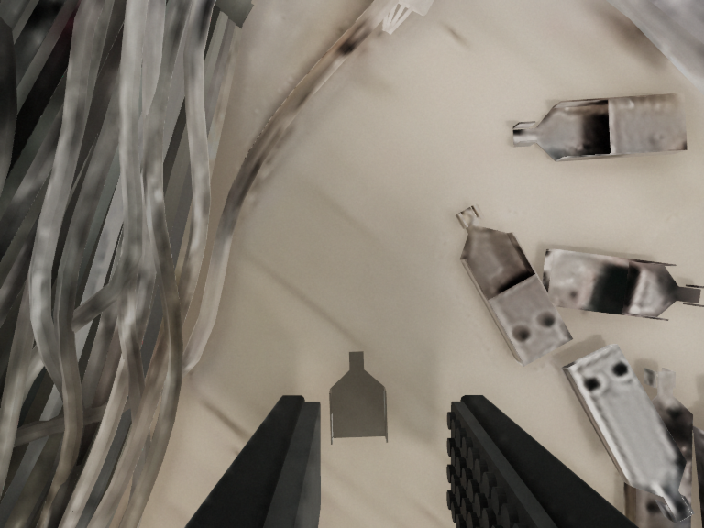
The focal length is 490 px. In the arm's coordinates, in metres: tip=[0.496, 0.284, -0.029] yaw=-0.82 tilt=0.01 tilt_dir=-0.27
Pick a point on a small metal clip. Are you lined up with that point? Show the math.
Small metal clip: at (358, 412)
Where the gripper would land: (377, 422)
Offset right in the picture ≈ -0.004 m
Offset up in the picture ≈ 0.003 m
Picture right, in the arm's axes = (cos(yaw), sin(yaw)) = (cos(-0.82), sin(-0.82)) = (0.682, -0.731)
Picture up, in the arm's axes = (-sin(yaw), cos(yaw)) = (0.731, 0.682)
Move = offset right × picture right + offset up × picture up = -0.004 × (0.682, -0.731) + 0.003 × (0.731, 0.682) = (-0.001, 0.005) m
New position = tip + move = (0.496, 0.284) + (-0.001, 0.005) = (0.495, 0.289) m
Length of the move = √((-0.001)² + 0.005²) = 0.005 m
Lined up (within 0.02 m)? 0.005 < 0.02, so yes
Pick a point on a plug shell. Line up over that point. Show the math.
Plug shell: at (656, 134)
Where the gripper would land: (377, 422)
Offset right in the picture ≈ 0.058 m
Offset up in the picture ≈ 0.062 m
Picture right, in the arm's axes = (cos(yaw), sin(yaw)) = (cos(-0.82), sin(-0.82)) = (0.682, -0.731)
Picture up, in the arm's axes = (-sin(yaw), cos(yaw)) = (0.731, 0.682)
Move = offset right × picture right + offset up × picture up = 0.058 × (0.682, -0.731) + 0.062 × (0.731, 0.682) = (0.085, 0.000) m
New position = tip + move = (0.496, 0.284) + (0.085, 0.000) = (0.581, 0.284) m
Length of the move = √(0.085² + 0.000²) = 0.085 m
Already lined up (within 0.02 m)? 0.085 ≥ 0.02, so no
